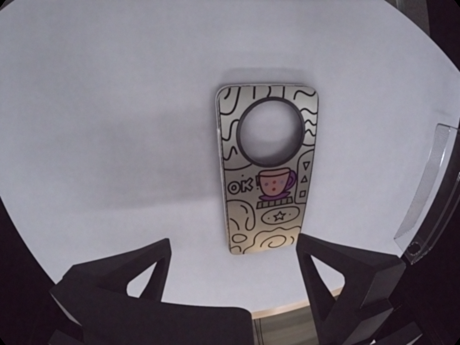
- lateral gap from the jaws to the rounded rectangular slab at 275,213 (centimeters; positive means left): -4.0
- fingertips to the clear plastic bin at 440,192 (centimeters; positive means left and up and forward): -33.5, 0.4, 5.6
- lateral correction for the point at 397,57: right
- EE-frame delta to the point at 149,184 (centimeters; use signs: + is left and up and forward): 7.1, 3.1, 3.8
